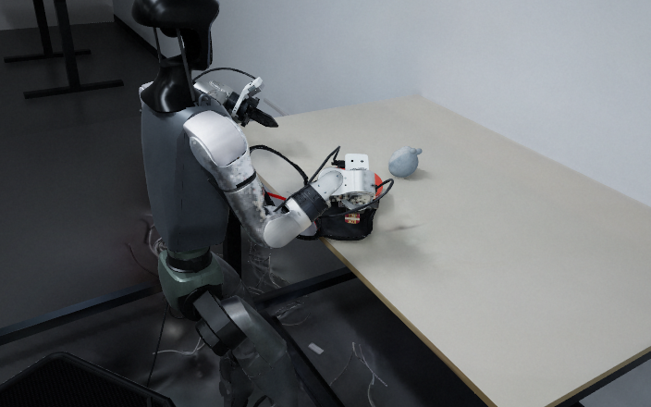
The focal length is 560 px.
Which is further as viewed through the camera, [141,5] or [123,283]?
[123,283]

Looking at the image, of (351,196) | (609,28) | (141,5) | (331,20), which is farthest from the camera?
(331,20)

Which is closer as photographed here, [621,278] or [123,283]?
[621,278]

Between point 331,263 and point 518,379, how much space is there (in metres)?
1.580

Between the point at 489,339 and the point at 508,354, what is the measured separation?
41 mm

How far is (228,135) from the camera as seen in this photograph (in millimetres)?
897

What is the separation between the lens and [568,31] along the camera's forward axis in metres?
1.481

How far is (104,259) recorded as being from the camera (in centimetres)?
237.2

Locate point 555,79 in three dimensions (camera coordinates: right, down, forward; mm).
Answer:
(637, -345, 1548)

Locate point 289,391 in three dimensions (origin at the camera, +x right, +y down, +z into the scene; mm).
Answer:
(-79, 418, 1243)

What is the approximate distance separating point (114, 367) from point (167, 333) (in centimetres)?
21.8

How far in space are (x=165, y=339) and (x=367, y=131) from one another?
3.375ft

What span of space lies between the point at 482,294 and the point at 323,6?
1.790 m

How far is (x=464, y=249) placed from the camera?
1.181 m

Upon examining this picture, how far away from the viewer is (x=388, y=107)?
1.908 metres

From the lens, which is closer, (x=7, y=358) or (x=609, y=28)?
(x=609, y=28)

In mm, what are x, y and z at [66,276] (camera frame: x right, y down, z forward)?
(-1055, 295, 2262)

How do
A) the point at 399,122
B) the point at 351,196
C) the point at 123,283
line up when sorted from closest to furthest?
the point at 351,196
the point at 399,122
the point at 123,283

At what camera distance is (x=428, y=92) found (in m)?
2.005

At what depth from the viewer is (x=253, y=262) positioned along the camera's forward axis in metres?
2.408

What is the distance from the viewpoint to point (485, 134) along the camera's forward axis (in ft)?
5.710

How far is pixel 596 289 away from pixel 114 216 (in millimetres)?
2210

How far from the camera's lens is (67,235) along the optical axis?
2.513 meters
